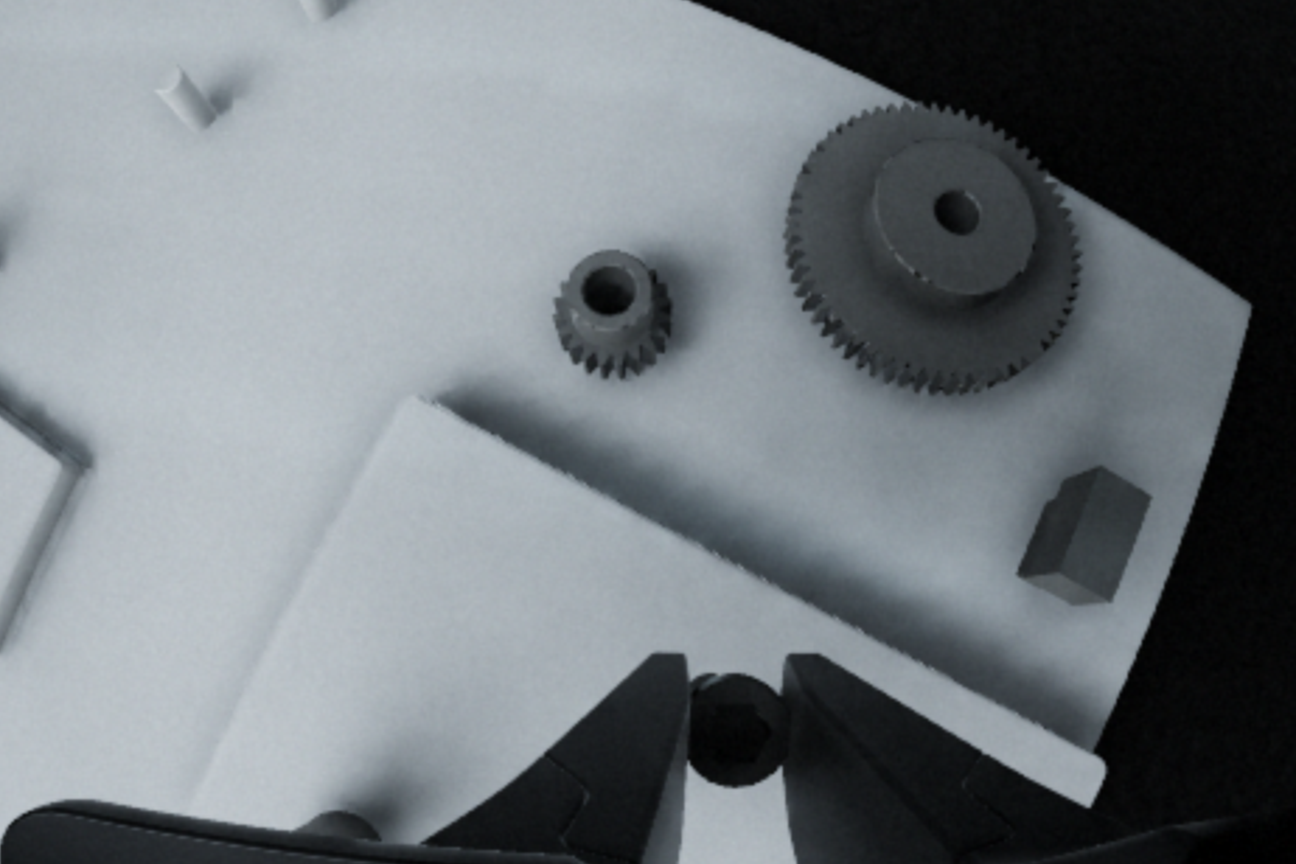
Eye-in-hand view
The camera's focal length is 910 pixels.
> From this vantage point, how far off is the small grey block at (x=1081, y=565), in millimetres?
About 140mm.
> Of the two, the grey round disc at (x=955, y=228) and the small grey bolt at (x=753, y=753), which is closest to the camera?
The small grey bolt.
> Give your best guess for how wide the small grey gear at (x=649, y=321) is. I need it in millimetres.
About 21mm.
